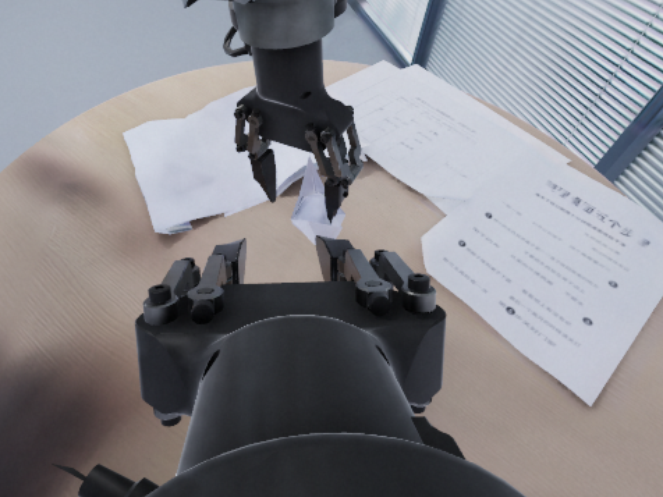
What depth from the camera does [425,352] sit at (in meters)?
0.121

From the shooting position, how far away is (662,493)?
0.371 meters

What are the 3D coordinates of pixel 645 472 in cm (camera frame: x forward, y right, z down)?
(37.7, 24.1, 17.0)

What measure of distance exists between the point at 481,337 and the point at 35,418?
15.90 inches

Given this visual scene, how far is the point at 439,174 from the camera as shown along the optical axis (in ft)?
1.778

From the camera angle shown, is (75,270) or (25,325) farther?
(75,270)

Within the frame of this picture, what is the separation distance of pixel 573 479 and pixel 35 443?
0.426 meters

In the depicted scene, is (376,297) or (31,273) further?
(31,273)

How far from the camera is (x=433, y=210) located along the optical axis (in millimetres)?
510

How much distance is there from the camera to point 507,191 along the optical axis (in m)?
0.539

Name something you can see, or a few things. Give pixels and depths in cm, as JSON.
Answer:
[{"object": "white printed instruction sheet", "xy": [543, 235], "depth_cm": 50.6}]

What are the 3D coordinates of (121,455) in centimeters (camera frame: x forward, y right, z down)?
(32.5, -16.9, 16.2)

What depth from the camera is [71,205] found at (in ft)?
1.474

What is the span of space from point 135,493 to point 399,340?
0.229 feet

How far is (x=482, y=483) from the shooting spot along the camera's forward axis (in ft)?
0.157

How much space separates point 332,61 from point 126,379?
0.588 metres

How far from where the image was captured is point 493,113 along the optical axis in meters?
0.636

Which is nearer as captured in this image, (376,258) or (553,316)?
(376,258)
